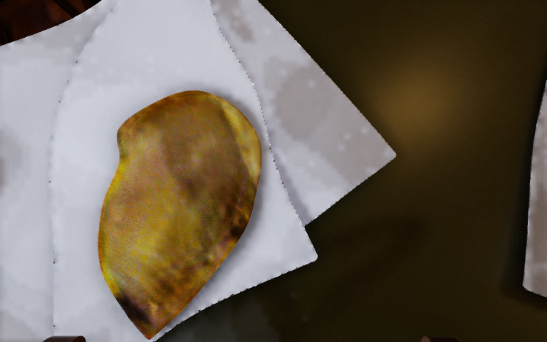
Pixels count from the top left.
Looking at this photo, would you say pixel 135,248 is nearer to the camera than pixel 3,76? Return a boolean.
True
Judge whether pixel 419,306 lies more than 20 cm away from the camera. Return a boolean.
False
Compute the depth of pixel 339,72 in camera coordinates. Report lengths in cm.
13.1 cm.
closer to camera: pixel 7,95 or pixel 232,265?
Pixel 232,265.
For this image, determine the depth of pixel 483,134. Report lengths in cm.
11.7 cm.
